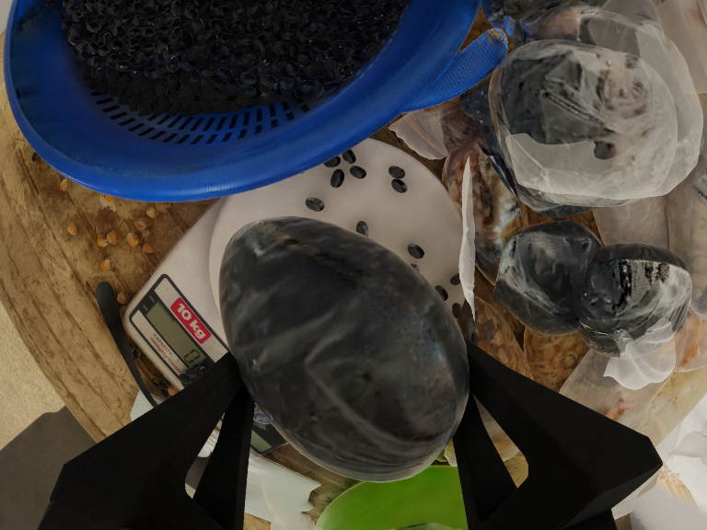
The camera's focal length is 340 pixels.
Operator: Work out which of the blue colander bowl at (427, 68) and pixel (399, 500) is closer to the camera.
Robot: the blue colander bowl at (427, 68)
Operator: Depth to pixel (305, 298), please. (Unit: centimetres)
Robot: 8.1 cm
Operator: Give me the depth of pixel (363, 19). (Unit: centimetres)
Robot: 15.7 cm
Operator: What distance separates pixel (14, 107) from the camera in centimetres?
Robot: 10.1 cm
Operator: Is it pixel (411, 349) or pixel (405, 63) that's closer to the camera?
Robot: pixel (411, 349)
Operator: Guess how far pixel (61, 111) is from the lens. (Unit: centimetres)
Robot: 12.1 cm
